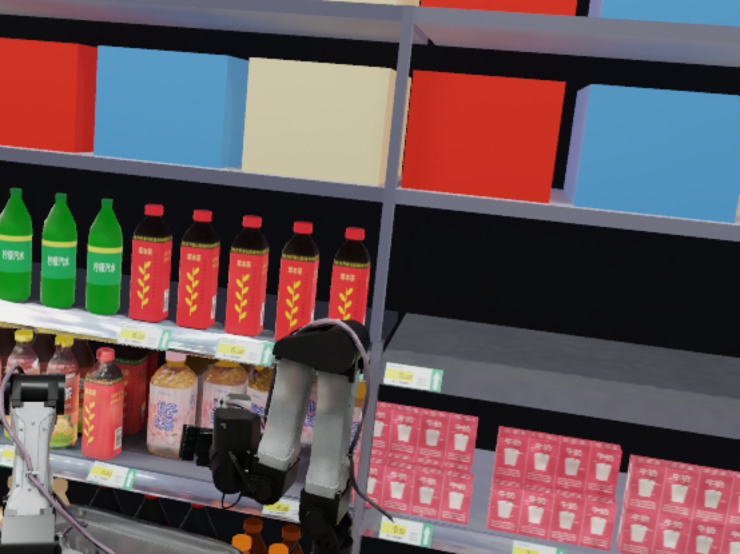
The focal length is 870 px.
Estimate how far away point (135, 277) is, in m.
1.656
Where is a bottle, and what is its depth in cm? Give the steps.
Position in the image: (302, 247)
Endpoints: (279, 285), (316, 288)
Apparent size = √((316 - 279)² + (288 - 285)²) = 37 px
Physical size ≈ 6.9 cm
Depth = focal length · physical size / apparent size = 870 · 6.9 / 37 = 162.2 cm
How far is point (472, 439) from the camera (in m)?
1.631
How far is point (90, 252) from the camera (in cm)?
167.4
